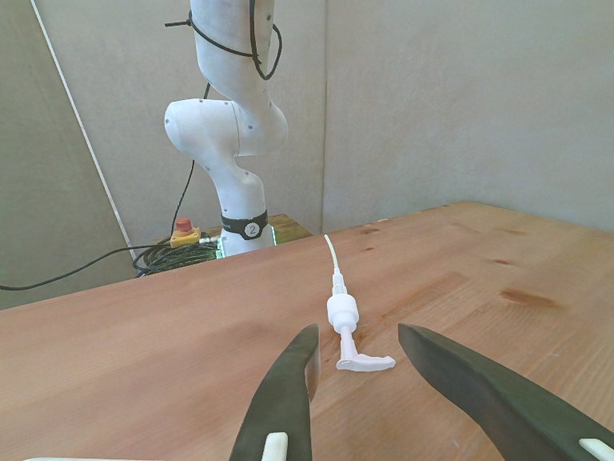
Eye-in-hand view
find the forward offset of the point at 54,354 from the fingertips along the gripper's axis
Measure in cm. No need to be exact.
3 cm
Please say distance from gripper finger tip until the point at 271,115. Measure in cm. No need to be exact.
43 cm
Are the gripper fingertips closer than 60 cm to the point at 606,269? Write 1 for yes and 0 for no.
1
